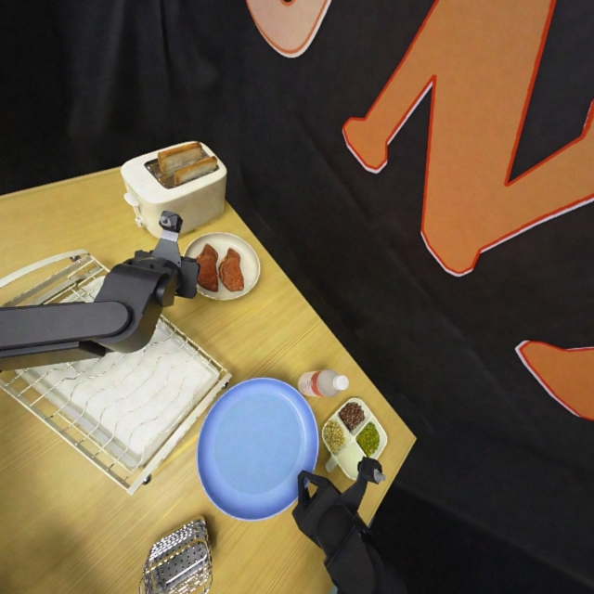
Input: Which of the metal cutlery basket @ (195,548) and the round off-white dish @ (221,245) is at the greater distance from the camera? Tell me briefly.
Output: The round off-white dish is the farther one.
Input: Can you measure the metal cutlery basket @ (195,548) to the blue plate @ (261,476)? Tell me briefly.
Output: Estimated: 242 mm.
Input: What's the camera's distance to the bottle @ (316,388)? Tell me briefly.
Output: Roughly 560 mm.
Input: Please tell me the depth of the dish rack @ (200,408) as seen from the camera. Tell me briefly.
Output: It's roughly 456 mm from the lens.
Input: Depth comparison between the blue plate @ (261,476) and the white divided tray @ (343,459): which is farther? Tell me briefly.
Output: It's the white divided tray.
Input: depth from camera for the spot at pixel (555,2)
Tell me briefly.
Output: Approximately 238 mm.
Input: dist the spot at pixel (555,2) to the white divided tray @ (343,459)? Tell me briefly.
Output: 851 mm or so.
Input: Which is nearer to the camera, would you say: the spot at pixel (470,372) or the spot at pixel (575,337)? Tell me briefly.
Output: The spot at pixel (575,337), it seems.
